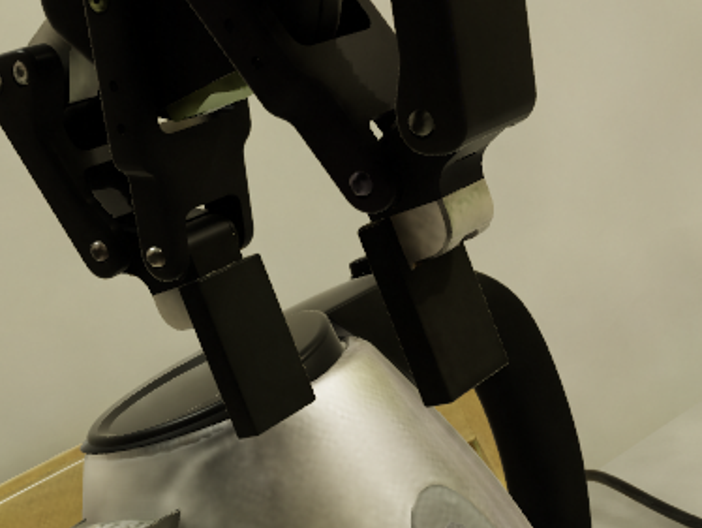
Please tell me the depth of the spot at (228,523) as seen from the camera. I need it in centimetres. Tell me briefly.
Answer: Somewhere near 31.2 cm.
What distance separates the spot at (250,292) from the spot at (167,399) (centimetres)? Tell me briefly.
Answer: About 8.1 cm, straight-line.
The spot at (250,292) vs the spot at (55,459): is the first one nearer the camera? (Y/N)
Answer: Y
What's the depth to the spot at (76,468) (centimetres)? Tell me briefly.
Answer: I'd say 67.6 cm.
If you measured straight from the spot at (550,438) to the spot at (55,459) with a ruler, what would you get (centimetres)? Tell me briefly.
Answer: Roughly 33.0 cm in a straight line.
Pick the nearer of the spot at (550,438) and the spot at (372,419). Tell me briefly.
Answer: Closer: the spot at (372,419)
